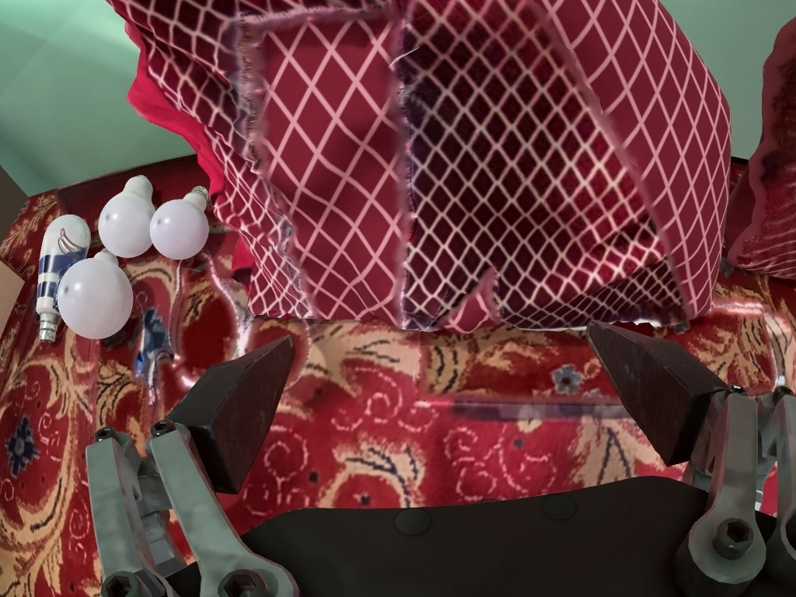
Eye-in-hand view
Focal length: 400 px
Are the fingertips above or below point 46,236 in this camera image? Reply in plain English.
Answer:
The fingertips appear below point 46,236 in the camera image.
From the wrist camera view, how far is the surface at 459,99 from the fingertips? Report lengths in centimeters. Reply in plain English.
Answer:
Measured at the fingertips, my distance to the surface at 459,99 is 12.7 cm.
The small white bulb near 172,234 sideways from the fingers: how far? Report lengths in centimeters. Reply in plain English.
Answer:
Laterally, the small white bulb near 172,234 lies away from the gripper tips by 23.1 cm to the left.
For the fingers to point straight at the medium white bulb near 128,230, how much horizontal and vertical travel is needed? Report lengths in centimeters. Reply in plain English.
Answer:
Before approaching the medium white bulb near 128,230, the arm must first move 29.6 cm to the left and 0.8 cm up.
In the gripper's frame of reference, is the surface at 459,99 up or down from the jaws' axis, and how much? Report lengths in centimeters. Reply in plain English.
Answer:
For the arm to point straight at the surface at 459,99, its up/down shift in the gripper's own frame is 9.0 cm up.
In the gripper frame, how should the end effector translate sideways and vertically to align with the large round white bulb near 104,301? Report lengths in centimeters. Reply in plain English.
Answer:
To line the gripper up with the large round white bulb near 104,301 in its own frame, it should move 28.3 cm to the left and 4.4 cm down.
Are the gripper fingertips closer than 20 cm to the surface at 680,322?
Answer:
no
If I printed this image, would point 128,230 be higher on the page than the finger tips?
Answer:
Yes.
